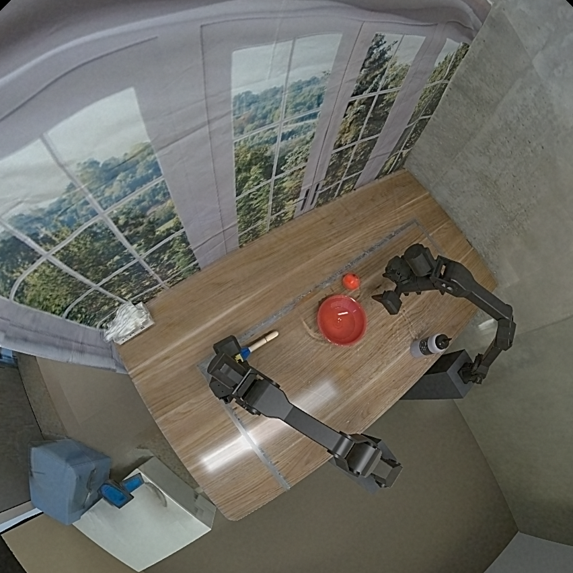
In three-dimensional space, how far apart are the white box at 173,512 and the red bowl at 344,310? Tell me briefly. The distance is about 130.0 centimeters.
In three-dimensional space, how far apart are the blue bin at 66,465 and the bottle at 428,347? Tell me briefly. The distance is about 169.5 centimeters.
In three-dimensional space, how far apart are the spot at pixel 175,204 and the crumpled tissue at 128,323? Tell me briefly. The distance is about 42.5 centimeters.
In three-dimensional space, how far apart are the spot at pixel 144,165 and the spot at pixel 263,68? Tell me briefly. The distance is about 25.7 centimeters.
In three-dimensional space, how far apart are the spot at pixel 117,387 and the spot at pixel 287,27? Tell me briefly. The distance is about 188.1 centimeters.
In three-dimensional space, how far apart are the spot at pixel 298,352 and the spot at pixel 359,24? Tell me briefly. The distance is about 87.1 centimeters.
